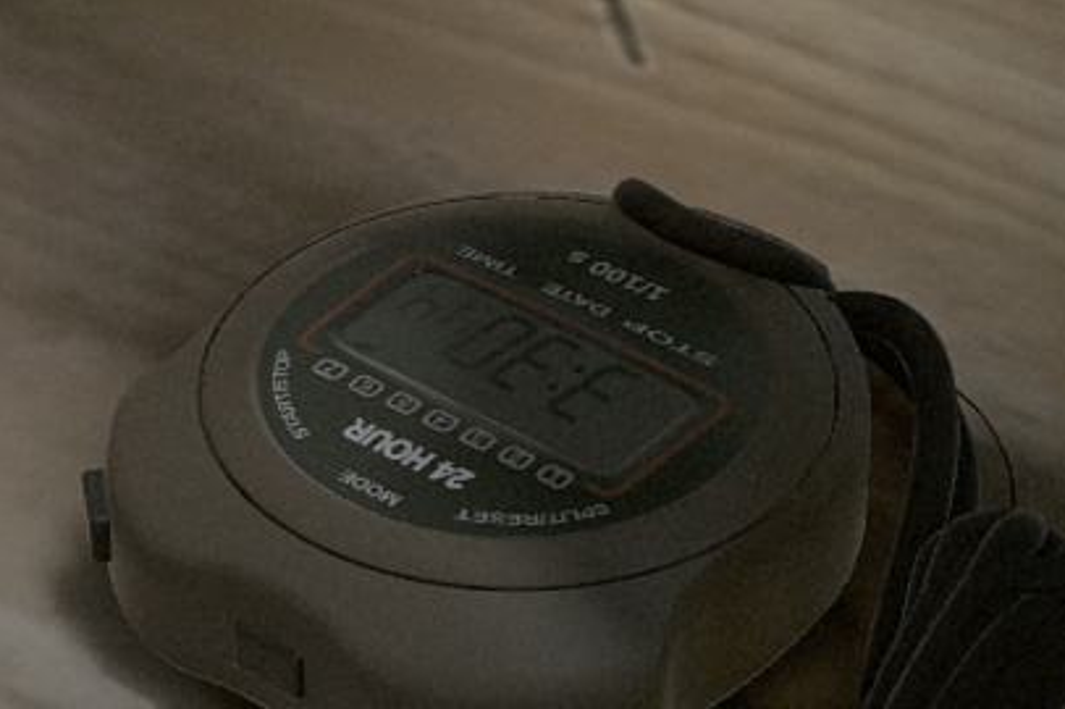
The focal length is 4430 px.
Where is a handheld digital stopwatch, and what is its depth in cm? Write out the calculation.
Pixel: (468, 552)
Opposite edges: (105, 449), (870, 449)
Apparent span = 870 − 105 = 765 px
Physical span ≈ 6.6 cm
Depth = focal length × physical span ÷ apparent span = 4430 × 6.6 ÷ 765 = 38.2 cm
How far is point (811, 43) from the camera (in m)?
0.461
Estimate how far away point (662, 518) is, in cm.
36.8
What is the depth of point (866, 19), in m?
0.465
